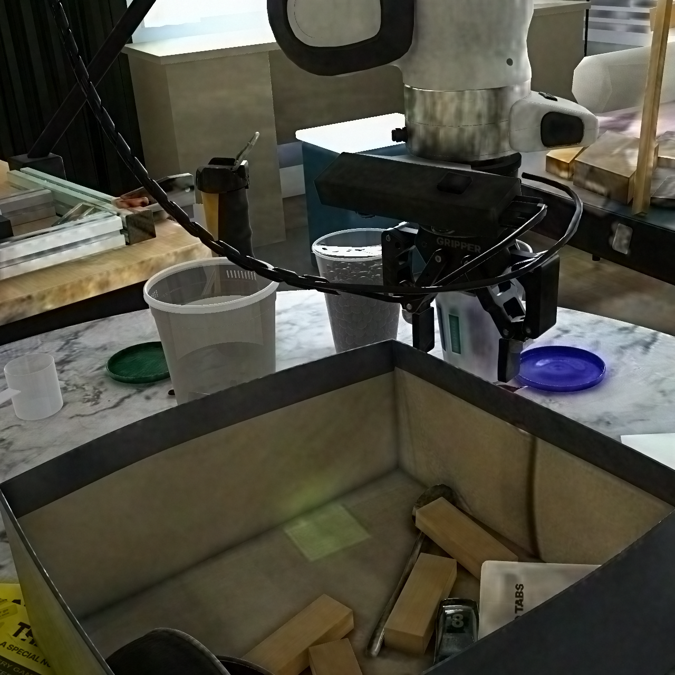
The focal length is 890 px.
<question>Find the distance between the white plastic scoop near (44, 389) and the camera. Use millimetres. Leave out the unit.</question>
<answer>838</answer>
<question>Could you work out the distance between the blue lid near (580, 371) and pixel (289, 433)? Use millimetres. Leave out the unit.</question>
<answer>340</answer>
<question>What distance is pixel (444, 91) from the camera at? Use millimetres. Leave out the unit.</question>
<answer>582</answer>
